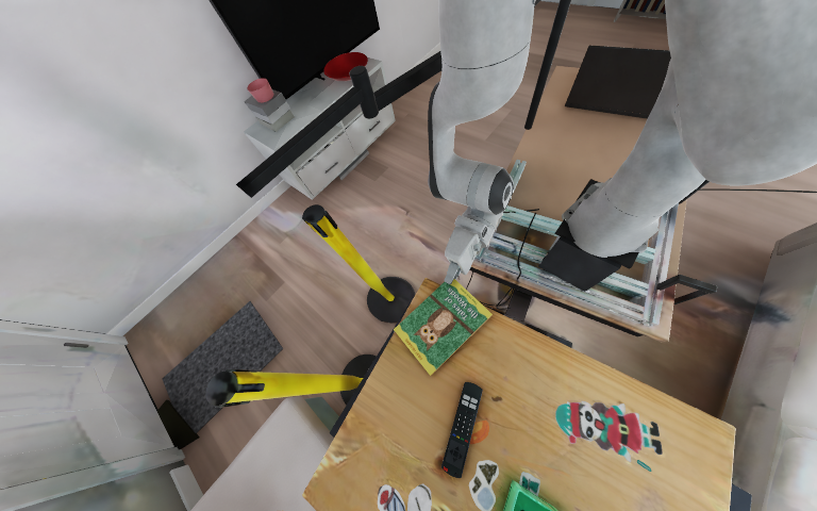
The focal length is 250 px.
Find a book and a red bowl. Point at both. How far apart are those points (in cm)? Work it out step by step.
Book: at (450, 323), depth ≈ 55.6 cm
Red bowl: at (348, 78), depth ≈ 174.7 cm
Difference in the image plane ≈ 150.6 cm
Depth difference = 174.7 - 55.6 = 119.1 cm
Total distance = sqrt(difference in the image plane^2 + depth difference^2) = sqrt(150.6^2 + 119.1^2) = 192.0 cm
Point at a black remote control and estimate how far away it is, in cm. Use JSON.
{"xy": [464, 422], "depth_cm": 46.9}
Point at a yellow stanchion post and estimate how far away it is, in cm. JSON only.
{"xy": [223, 395], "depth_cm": 52.2}
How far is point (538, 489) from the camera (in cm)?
42.4
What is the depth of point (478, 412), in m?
0.486
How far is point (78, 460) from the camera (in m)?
1.077
